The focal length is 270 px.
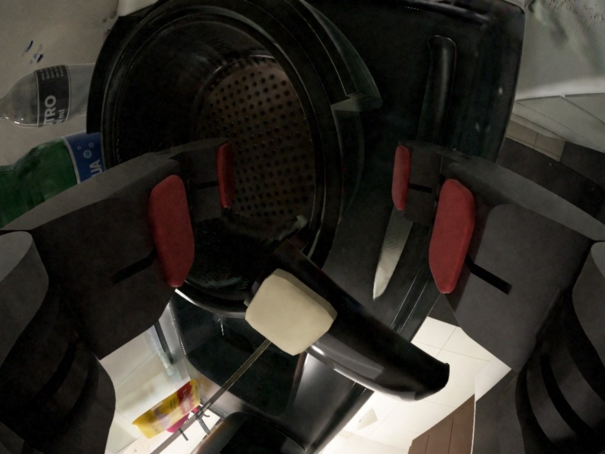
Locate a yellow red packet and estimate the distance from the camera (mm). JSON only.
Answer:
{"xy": [174, 406], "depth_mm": 555}

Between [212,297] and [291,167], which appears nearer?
[212,297]

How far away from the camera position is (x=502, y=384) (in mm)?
1005

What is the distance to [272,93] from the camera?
207 millimetres

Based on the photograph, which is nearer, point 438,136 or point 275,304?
point 275,304

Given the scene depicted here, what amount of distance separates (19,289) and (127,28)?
20.6 cm

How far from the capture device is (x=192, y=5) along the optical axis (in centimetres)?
10.2

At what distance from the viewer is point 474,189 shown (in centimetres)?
6.2

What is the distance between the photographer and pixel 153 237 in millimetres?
67

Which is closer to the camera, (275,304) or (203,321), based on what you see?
(275,304)

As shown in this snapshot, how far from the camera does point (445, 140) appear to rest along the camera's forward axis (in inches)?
7.02

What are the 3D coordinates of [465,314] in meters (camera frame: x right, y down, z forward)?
(0.047, 0.025, 0.064)

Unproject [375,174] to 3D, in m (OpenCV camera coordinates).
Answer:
(0.061, -0.044, 0.215)

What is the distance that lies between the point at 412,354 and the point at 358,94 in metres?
0.12

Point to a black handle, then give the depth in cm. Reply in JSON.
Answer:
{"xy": [439, 96], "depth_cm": 15.4}

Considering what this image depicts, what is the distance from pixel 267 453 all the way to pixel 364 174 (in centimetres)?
85.2

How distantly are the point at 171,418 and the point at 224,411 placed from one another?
181 millimetres

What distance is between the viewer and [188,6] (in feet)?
0.34

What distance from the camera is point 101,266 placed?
5.2 centimetres
